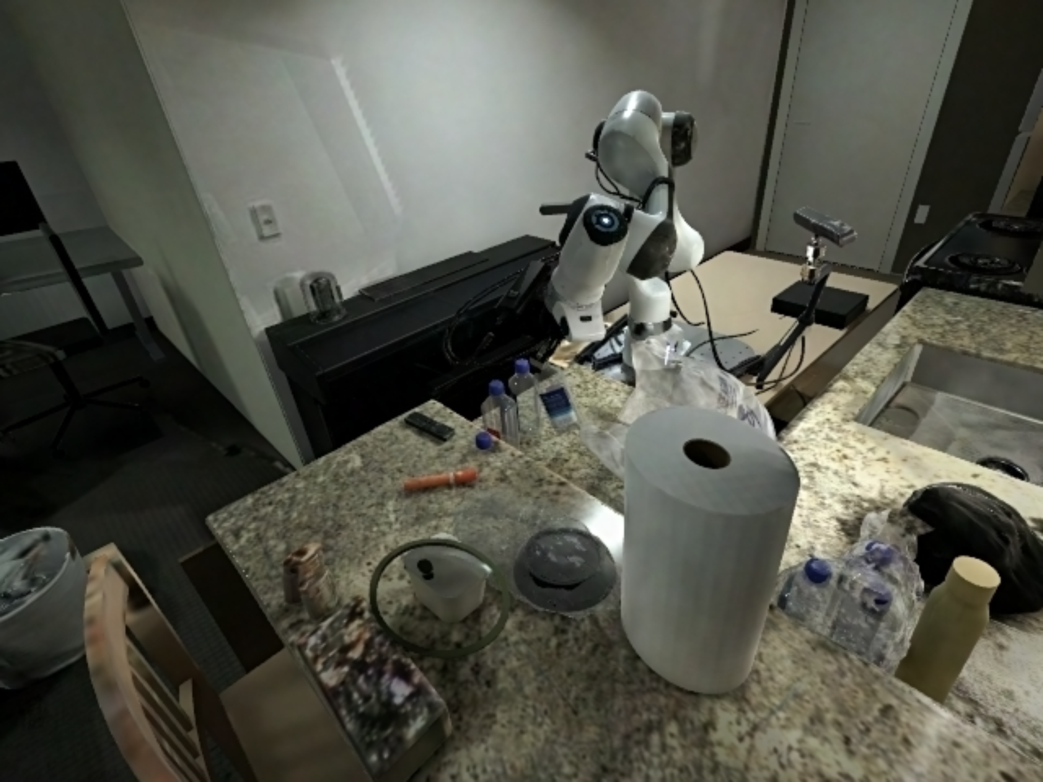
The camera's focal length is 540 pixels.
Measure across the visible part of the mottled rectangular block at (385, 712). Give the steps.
True size ~ 20.3 cm
Edge pixels: (319, 625), (423, 762)
Size in the image = sqrt((423 - 319)**2 + (762 - 625)**2) = 172 px
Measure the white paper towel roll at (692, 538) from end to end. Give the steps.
True size ~ 31.2 cm
Edge pixels: (659, 674), (724, 413)
Size in the image = sqrt((724 - 659)**2 + (674 - 413)**2) = 269 px
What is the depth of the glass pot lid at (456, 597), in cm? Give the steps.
True size ~ 17.9 cm
Edge pixels: (370, 597), (510, 597)
Size in the image = 510 - 370 = 140 px
Distance from the camera = focal length * true size / size in the image = 540 * 17.9 / 140 = 69.0 cm
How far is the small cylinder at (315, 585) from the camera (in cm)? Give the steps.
True size ~ 6.6 cm
Edge pixels: (309, 570), (327, 612)
Size in the image = sqrt((327 - 309)**2 + (612 - 570)**2) = 46 px
Distance from the camera = focal length * true size / size in the image = 540 * 6.6 / 46 = 77.5 cm
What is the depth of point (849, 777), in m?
0.538
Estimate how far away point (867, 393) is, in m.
1.288
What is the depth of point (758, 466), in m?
0.510
